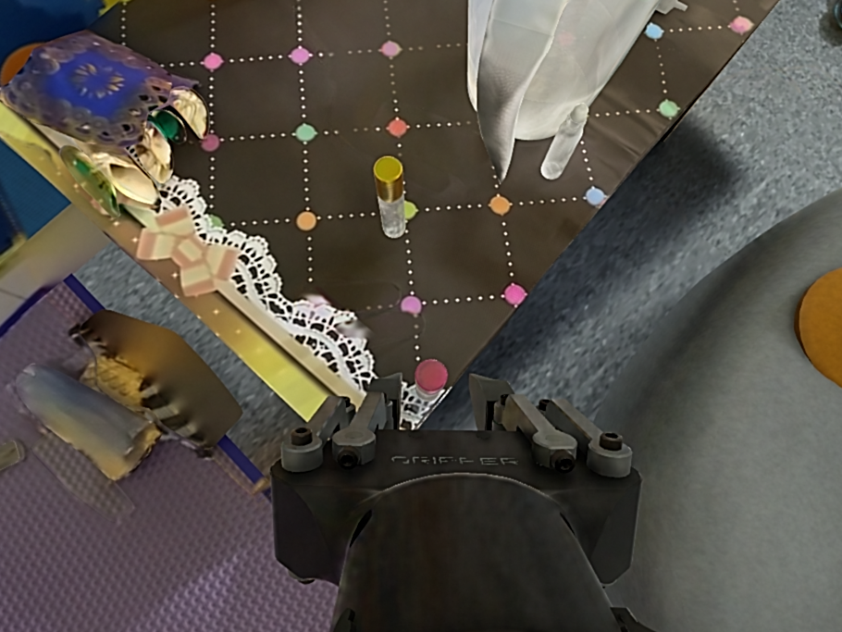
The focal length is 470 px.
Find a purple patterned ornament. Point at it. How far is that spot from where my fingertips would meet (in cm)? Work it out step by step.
Where the fingertips would meet: at (435, 379), depth ≈ 23.4 cm
Purple patterned ornament: at (85, 68), depth ≈ 34.0 cm
Ahead = object depth − fingertip depth = 34.0 − 23.4 = 10.6 cm
Right of the fingertips ≈ -24.8 cm
Down from the fingertips ≈ -21.6 cm
Total distance = √(ahead² + right² + down²) = √(10.6² + (-24.8)² + (-21.6)²) = 34.6 cm
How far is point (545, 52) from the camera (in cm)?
22.6
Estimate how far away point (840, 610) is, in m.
0.280
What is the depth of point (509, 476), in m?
0.115
